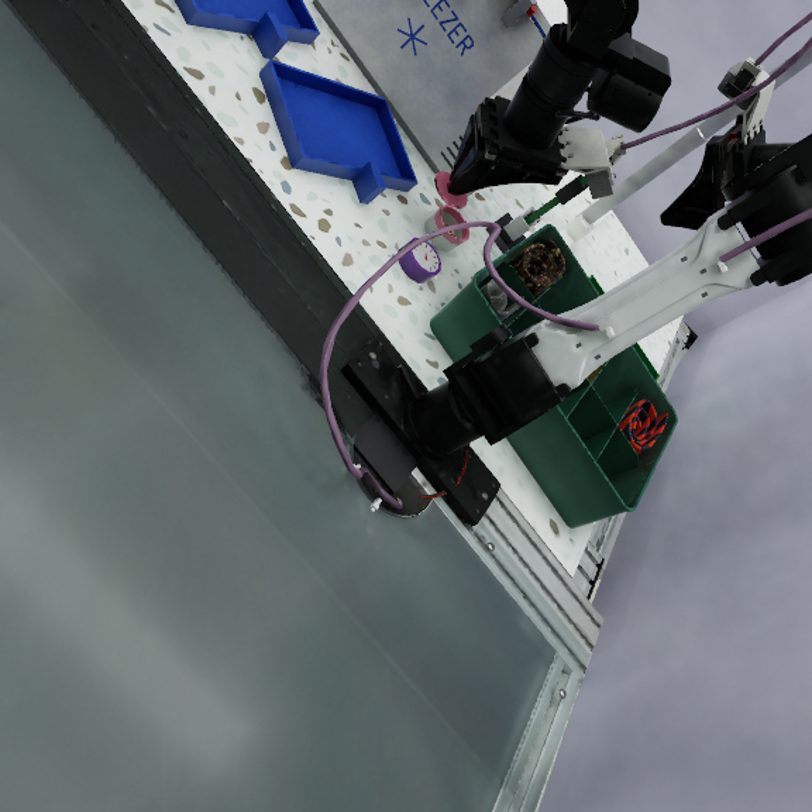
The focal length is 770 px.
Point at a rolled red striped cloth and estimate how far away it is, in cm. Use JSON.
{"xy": [642, 420], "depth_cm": 99.5}
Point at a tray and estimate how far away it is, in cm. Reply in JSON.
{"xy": [344, 150], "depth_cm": 84.0}
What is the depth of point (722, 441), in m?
1.022
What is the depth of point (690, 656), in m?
0.715
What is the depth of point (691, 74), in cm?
121.8
